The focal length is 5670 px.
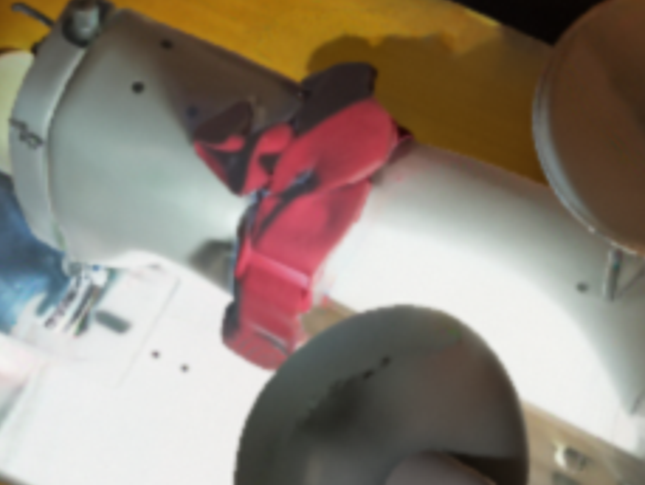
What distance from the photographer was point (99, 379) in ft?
7.56

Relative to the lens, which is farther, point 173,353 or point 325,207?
point 173,353

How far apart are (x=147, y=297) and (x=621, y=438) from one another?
290 mm

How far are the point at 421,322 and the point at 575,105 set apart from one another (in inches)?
4.61

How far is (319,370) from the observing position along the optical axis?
201.8 centimetres

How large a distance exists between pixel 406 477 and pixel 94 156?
0.720 feet

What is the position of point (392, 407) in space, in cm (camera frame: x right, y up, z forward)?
(2.5, -5.8, 201.0)

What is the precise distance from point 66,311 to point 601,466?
296 mm

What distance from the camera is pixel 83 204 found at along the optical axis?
2175 millimetres

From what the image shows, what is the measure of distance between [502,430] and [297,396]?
76mm

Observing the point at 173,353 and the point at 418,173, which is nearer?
the point at 418,173

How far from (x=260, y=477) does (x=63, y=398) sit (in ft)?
0.97

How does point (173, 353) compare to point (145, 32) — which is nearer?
point (145, 32)

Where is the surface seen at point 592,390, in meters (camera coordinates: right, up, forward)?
(0.100, -0.055, 2.102)

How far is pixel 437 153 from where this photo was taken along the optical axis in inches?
84.50

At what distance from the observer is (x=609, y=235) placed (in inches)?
81.52

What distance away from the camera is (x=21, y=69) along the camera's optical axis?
2.37 m

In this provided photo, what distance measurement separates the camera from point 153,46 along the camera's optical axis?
215.6 centimetres

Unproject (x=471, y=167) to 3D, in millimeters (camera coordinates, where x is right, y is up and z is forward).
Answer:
(56, 28, 2142)

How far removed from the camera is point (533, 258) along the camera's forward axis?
2116mm

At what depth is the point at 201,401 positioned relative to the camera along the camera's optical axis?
230.0cm
